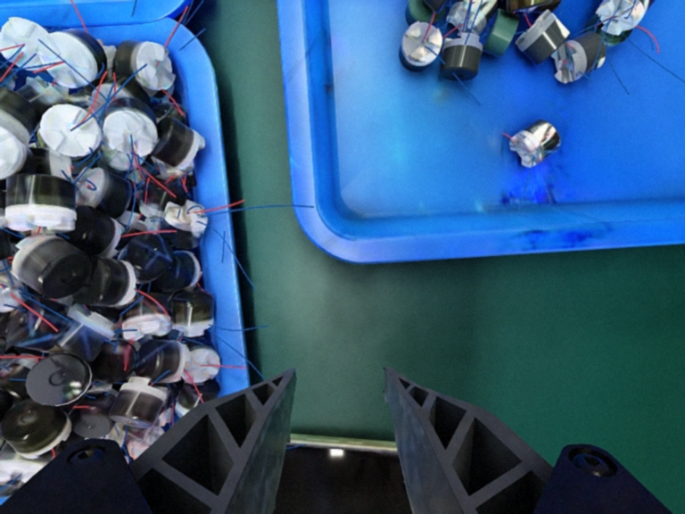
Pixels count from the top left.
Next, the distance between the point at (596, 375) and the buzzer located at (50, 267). 29.1 centimeters
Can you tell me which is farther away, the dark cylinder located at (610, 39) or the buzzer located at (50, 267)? The dark cylinder
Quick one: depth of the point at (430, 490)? 6.7 centimeters
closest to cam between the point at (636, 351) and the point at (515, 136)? The point at (515, 136)
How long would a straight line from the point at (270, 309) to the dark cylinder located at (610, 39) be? 23.8 centimeters
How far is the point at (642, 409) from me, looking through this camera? 24.3 centimeters
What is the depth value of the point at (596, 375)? 23.9 centimeters
